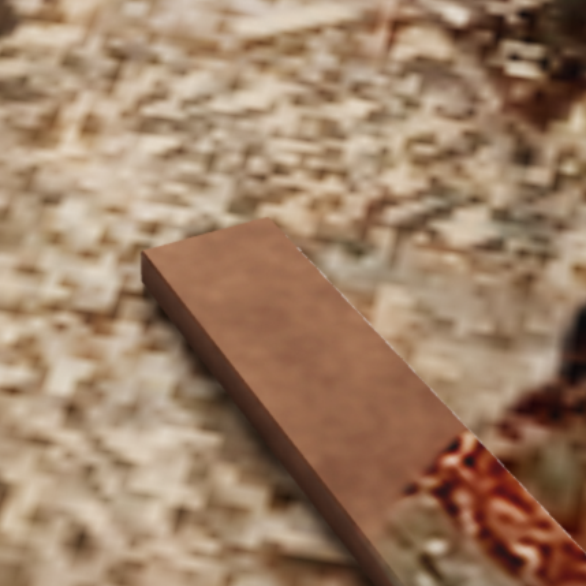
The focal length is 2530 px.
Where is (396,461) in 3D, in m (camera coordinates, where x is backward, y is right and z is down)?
(-0.495, 0.020, 0.033)

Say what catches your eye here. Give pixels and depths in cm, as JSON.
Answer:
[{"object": "reddish-brown wood scrap", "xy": [370, 461], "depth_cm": 49.5}]

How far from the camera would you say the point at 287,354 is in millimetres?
514

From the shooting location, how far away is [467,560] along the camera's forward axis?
478 millimetres

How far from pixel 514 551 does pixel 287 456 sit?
2.00 inches

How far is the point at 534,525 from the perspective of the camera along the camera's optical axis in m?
0.48

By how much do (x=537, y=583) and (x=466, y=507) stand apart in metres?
0.02

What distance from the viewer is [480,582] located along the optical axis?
1.556ft

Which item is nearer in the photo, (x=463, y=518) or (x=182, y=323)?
(x=463, y=518)

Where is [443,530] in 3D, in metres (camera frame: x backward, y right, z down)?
(-0.483, 0.029, 0.045)

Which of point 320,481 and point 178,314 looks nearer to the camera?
point 320,481

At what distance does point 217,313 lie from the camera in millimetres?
522

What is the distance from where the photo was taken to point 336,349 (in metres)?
0.52

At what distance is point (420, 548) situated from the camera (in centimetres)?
48.0

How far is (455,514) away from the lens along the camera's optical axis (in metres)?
0.49

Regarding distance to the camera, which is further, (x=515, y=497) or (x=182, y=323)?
(x=182, y=323)

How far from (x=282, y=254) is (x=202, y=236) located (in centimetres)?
1.8
